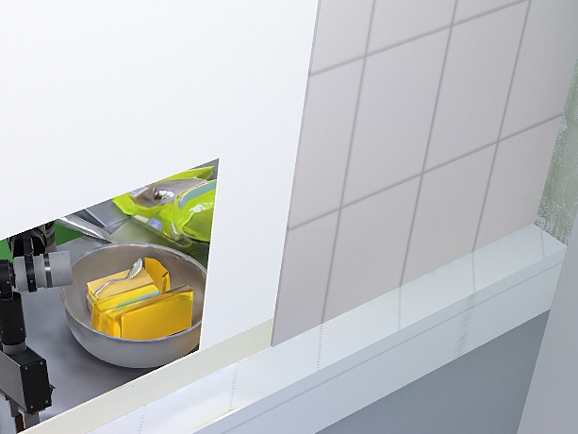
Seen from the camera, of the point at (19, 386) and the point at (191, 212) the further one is the point at (191, 212).
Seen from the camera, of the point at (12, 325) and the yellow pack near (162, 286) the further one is the yellow pack near (162, 286).
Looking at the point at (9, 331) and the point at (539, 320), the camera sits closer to the point at (9, 331).
